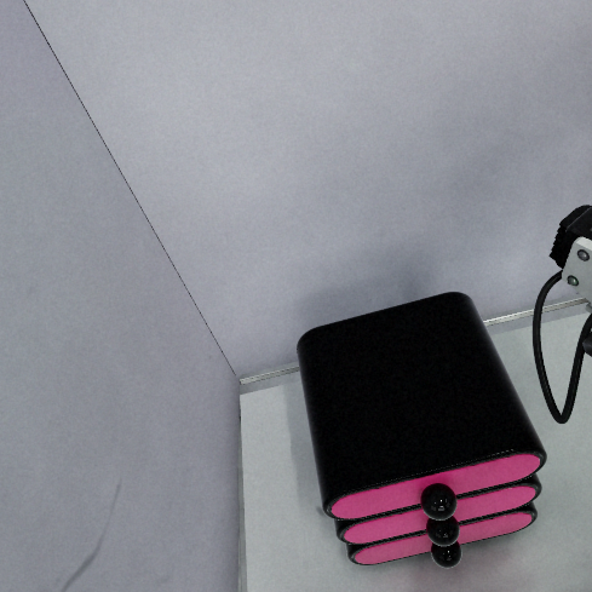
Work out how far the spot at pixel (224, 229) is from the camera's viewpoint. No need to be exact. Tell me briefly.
Maybe 67 centimetres.
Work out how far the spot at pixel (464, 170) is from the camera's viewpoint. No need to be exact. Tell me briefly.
Maybe 64 centimetres.
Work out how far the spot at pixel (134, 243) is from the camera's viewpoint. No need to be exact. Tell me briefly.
Maybe 60 centimetres.
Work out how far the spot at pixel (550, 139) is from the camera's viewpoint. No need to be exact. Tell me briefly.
Maybe 63 centimetres.
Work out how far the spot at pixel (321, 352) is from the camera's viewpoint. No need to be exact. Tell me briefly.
Maybe 58 centimetres.
